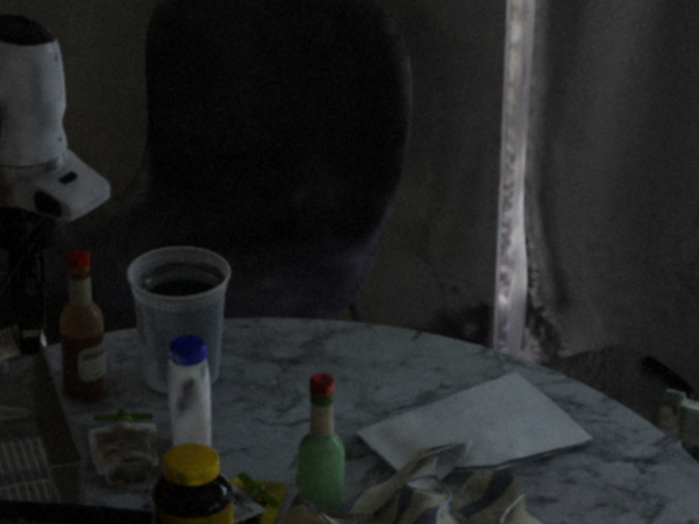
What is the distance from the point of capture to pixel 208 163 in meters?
4.049

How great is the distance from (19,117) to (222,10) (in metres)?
1.448

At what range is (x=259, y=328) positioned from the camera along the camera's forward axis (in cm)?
314.2

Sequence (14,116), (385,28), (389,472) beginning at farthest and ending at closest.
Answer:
(385,28), (389,472), (14,116)

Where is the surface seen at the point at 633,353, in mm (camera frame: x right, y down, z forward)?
(428, 138, 3981)

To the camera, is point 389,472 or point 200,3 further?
point 200,3

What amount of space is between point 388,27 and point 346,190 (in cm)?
26.6

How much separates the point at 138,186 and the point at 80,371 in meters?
1.095

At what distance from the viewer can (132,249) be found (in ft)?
12.791

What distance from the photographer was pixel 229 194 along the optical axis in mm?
4025

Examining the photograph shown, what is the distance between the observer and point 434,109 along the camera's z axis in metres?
4.054

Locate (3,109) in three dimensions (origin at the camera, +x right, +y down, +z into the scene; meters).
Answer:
(-0.328, -0.144, 2.532)

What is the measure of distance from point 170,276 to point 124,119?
1300mm

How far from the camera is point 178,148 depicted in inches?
159.91

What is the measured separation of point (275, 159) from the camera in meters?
4.014

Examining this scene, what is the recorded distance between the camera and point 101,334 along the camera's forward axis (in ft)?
9.761

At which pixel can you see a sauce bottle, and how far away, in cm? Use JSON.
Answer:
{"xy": [74, 336], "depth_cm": 295.9}

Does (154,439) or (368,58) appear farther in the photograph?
(368,58)
